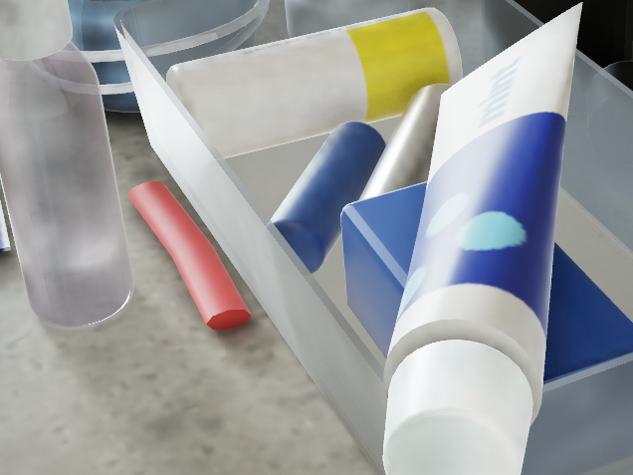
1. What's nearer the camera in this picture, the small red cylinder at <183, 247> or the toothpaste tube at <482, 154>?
the toothpaste tube
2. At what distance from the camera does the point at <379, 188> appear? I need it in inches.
about 15.1in
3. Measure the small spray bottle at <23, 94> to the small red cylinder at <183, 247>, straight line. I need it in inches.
about 2.9in
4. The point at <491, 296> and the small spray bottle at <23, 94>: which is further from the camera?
the small spray bottle at <23, 94>
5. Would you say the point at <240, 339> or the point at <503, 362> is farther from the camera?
the point at <240, 339>
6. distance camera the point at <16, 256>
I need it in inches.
about 16.3in
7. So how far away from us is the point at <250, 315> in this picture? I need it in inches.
about 14.9in
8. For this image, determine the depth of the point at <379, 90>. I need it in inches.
about 17.1in
